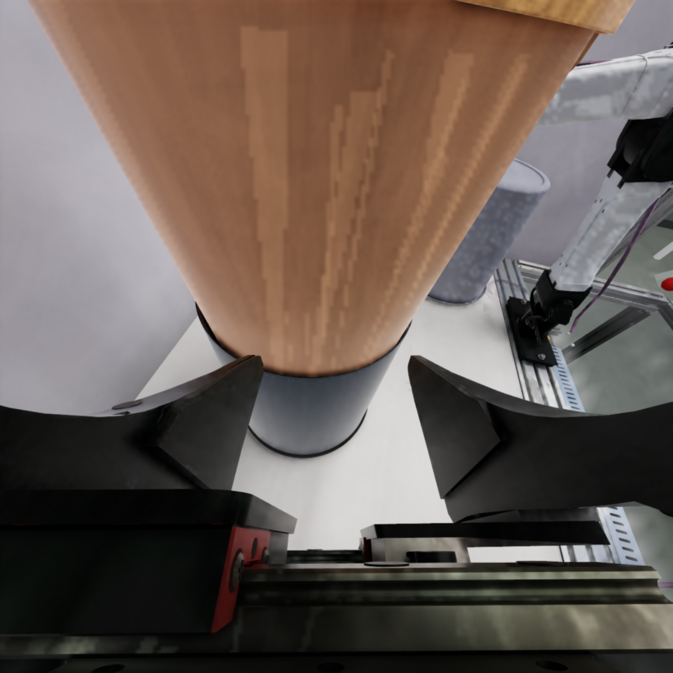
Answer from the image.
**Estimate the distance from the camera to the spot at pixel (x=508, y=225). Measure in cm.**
50.7 cm.

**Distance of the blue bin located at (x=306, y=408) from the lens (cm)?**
25.2 cm.

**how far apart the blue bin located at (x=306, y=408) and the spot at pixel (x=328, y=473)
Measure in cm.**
21.0 cm.

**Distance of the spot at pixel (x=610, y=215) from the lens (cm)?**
39.2 cm.

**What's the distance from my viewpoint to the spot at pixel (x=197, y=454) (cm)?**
8.7 cm.

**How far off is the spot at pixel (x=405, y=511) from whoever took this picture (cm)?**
38.4 cm.

